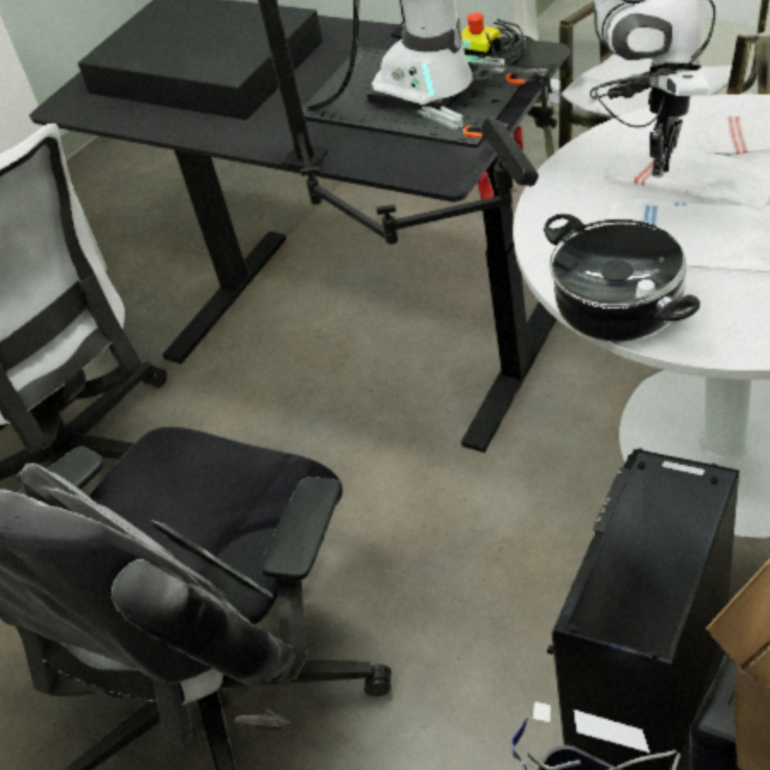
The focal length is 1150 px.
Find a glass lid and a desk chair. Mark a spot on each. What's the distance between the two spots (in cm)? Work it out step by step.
Glass lid: pixel (647, 271), depth ~ 210.5 cm
Desk chair: pixel (174, 626), depth ~ 169.1 cm
Difference in the image plane ~ 96.7 cm
Depth difference = 210.5 - 169.1 = 41.4 cm
Distance = sqrt(difference in the image plane**2 + depth difference**2) = sqrt(96.7**2 + 41.4**2) = 105.2 cm
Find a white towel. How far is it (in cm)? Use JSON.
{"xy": [745, 177], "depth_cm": 239.7}
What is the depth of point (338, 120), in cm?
255.6
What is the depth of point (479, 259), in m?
3.462
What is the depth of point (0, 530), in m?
1.624
